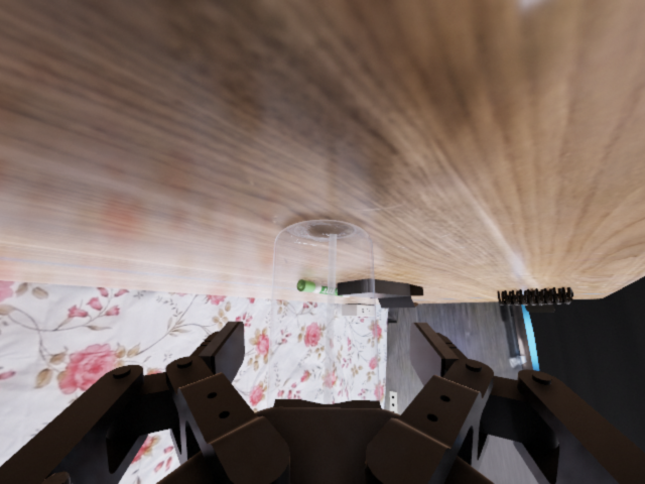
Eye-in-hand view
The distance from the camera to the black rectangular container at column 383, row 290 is 15.5 in.
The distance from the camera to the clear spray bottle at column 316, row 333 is 5.1 in.
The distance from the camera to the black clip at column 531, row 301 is 19.9 in.
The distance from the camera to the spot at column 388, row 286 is 15.9 in.
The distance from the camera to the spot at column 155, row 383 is 3.7 in.
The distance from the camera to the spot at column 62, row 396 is 18.1 in.
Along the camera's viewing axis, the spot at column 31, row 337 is 17.4 in out.
